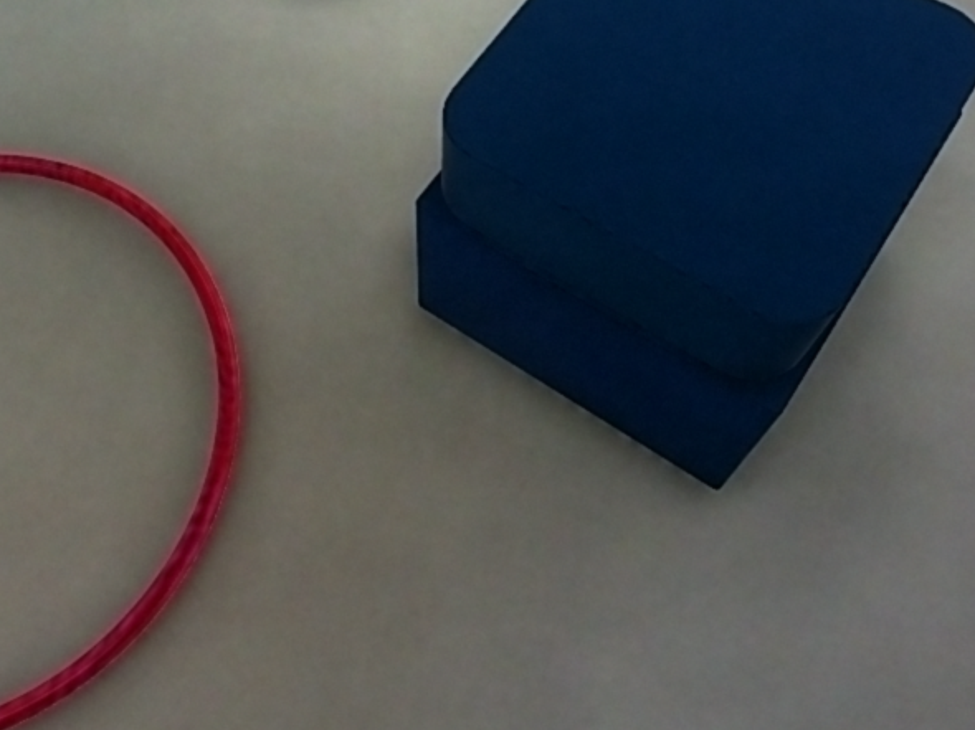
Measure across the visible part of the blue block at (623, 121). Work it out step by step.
True span ≈ 6.0 cm
Opposite edges: (491, 41), (869, 269)
Span in pixels = √((869 - 491)² + (269 - 41)²) = 441 px
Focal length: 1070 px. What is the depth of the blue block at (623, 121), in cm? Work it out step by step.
Distance = focal length · true span / span in pixels = 1070 · 6.0 / 441 = 14.6 cm
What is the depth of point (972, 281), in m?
0.194
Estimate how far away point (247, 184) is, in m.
0.218
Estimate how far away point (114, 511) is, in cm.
18.9
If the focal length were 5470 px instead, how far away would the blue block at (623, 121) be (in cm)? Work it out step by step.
Distance = focal length · true span / span in pixels = 5470 · 6.0 / 441 = 74.4 cm
